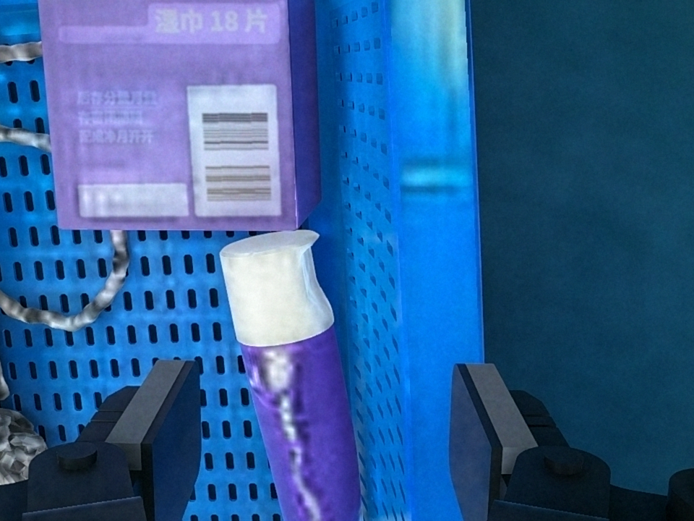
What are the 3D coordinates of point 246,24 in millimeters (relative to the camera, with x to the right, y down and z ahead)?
(-26, -61, 225)

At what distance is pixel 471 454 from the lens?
0.136 m

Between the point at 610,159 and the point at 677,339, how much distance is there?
0.211 ft

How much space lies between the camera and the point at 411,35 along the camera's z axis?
6.72 inches

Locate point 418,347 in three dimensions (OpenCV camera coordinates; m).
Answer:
(0.015, 0.019, 0.185)

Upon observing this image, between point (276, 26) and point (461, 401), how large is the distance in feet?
0.396

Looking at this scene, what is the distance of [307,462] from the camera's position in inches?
10.43

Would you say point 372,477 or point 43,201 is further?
point 43,201

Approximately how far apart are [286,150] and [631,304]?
0.424 feet

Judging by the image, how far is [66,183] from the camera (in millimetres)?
239

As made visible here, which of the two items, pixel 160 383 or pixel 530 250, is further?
pixel 530 250

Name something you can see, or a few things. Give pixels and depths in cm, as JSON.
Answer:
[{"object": "purple tube", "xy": [319, 484], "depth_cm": 26.6}]

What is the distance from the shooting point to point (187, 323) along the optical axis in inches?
11.65

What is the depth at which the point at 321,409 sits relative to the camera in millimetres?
266

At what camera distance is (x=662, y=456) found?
295 millimetres

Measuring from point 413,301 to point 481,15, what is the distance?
0.123 m

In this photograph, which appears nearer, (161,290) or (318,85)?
(318,85)

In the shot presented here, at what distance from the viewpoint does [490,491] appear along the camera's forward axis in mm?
121
